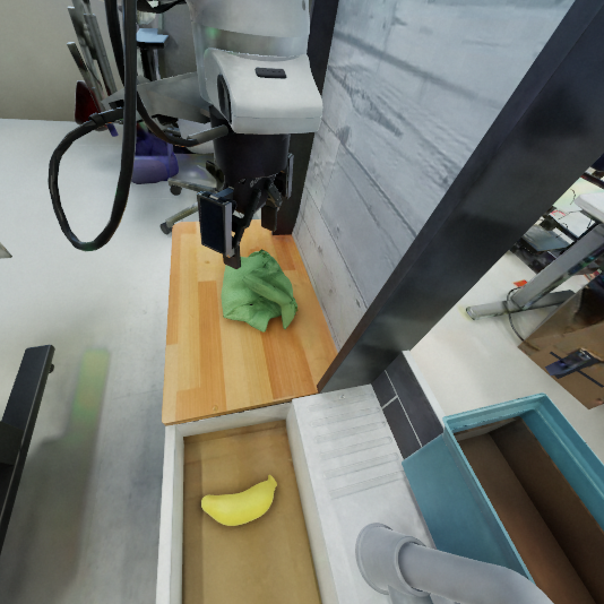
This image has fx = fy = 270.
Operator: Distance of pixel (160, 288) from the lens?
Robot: 1114 millimeters.
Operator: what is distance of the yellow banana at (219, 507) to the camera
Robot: 330 millimeters.
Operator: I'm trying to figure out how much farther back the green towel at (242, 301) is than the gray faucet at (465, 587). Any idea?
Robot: 249 millimeters.
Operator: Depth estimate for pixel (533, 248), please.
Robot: 1570 millimeters.
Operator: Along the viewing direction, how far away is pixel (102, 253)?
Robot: 1174 millimeters.
